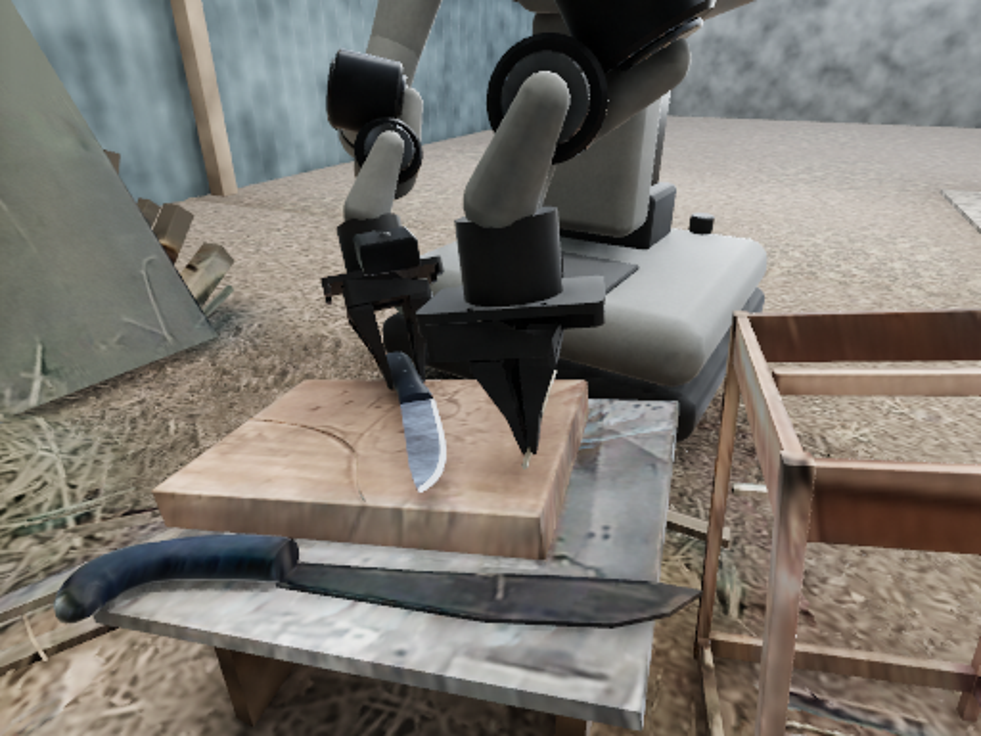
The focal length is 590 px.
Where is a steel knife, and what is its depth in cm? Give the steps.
Position in the image: (420, 436)
Opposite edges: (402, 423), (438, 415)
Size in pixels = √((438 - 402)² + (423 - 415)²) = 37 px
Real size ≈ 2.7 cm
Distance from the camera = focal length × real size / size in pixels = 590 × 2.7 / 37 = 43.1 cm
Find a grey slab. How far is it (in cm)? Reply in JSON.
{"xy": [516, 664], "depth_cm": 29.1}
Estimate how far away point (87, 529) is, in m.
0.674
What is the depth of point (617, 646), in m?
0.292
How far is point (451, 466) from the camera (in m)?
0.407
